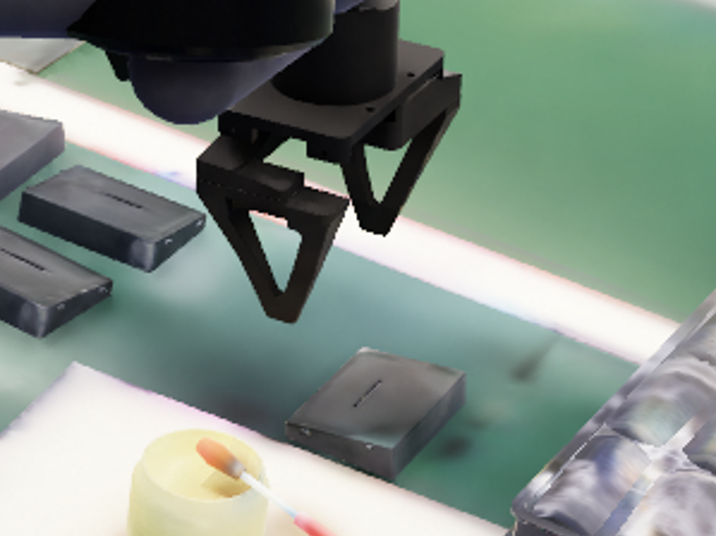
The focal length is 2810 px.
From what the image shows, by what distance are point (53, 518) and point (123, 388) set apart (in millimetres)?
105

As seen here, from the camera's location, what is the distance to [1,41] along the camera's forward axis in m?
1.56

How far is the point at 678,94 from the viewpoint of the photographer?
5.345ft

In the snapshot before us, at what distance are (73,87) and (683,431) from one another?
483 mm

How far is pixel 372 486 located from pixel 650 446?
0.14m

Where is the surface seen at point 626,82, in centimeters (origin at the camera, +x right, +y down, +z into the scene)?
(15.6, -10.8, 163.3)

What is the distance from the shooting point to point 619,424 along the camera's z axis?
1192 millimetres

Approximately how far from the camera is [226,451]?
1188mm

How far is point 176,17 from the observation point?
0.81 metres

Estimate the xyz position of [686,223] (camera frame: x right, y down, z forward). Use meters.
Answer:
(0.176, -0.024, 1.505)

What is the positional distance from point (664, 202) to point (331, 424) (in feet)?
1.04

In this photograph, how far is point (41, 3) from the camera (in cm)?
82.0

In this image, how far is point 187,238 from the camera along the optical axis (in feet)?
4.64

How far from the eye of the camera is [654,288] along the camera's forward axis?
144.5cm

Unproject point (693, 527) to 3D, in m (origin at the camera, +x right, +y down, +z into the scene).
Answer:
(0.136, 0.105, 1.137)

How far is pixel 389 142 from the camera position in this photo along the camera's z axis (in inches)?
49.24

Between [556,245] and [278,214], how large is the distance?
0.915 feet
